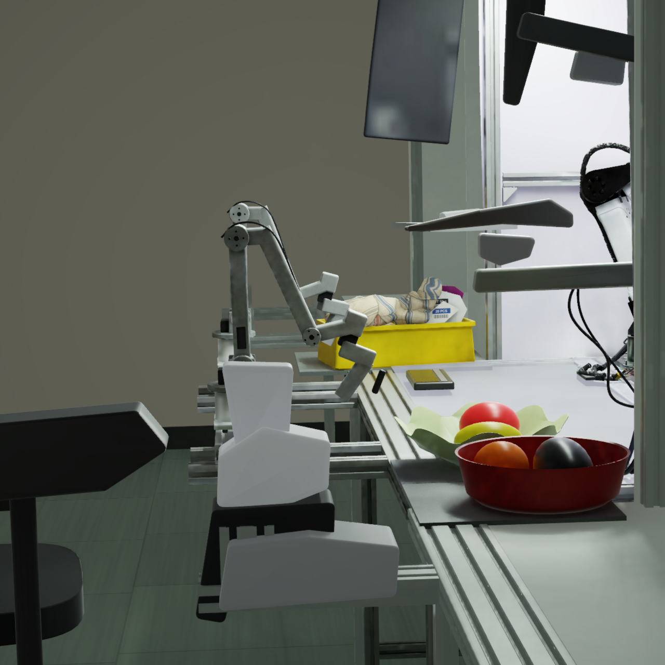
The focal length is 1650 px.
how far is the spot at pixel (43, 619) from the flat rectangular box seen at (420, 381) in real life
In m, please. Round it.
0.8 metres.
As seen in the photo, which lies farther from the camera: the flat rectangular box seen at (420, 381) or the spot at pixel (239, 291)?
The flat rectangular box seen at (420, 381).
Work out how far the spot at pixel (612, 516) is from the camera's viewpoint. In m, please. Round it.
2.1 metres.
